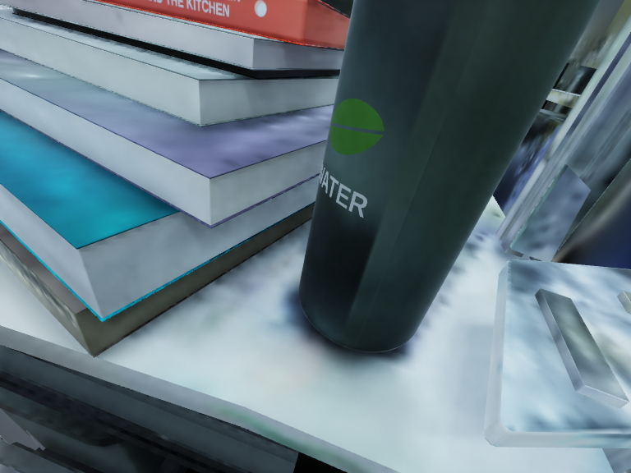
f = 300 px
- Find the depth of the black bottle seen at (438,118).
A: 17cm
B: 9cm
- B
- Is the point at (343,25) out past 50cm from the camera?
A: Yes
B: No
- B
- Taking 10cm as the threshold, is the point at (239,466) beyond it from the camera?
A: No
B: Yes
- B
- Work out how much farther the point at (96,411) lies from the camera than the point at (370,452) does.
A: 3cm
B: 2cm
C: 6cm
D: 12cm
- D
